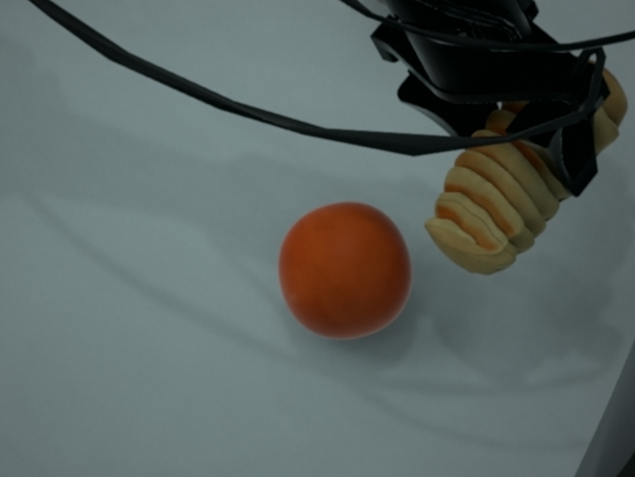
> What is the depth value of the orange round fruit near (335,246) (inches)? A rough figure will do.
41
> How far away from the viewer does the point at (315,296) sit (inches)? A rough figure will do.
41
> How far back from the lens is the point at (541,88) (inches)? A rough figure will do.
37
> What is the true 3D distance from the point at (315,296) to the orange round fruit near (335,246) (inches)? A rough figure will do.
1
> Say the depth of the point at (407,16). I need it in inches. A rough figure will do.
37
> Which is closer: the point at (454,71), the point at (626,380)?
point at (454,71)
